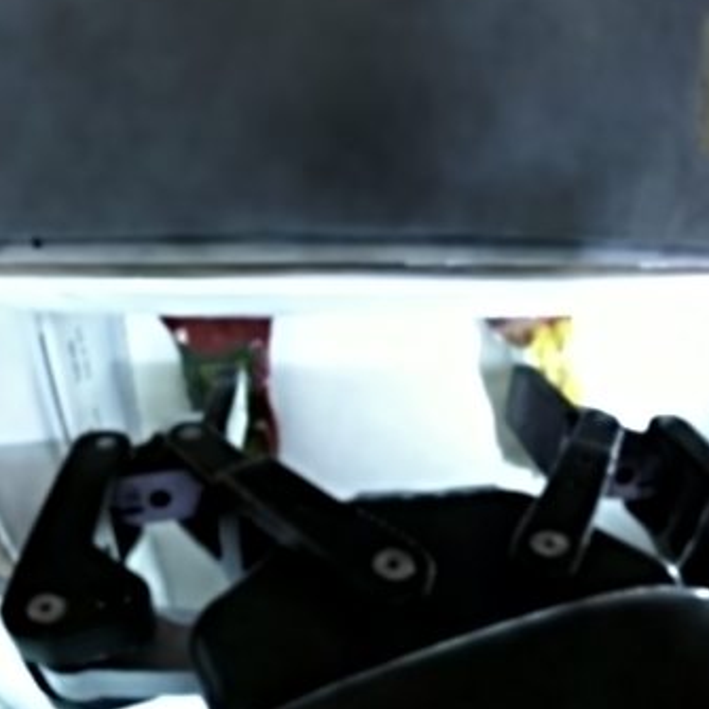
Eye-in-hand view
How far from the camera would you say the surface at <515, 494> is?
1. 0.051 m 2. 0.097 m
2
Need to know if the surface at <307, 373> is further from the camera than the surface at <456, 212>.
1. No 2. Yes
2
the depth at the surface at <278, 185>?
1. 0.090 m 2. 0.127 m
2
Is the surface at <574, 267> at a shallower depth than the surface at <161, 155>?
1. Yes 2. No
2
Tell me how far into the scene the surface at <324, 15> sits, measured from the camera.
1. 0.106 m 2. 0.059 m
1
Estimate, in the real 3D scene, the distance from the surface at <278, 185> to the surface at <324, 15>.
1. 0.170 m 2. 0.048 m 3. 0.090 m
2
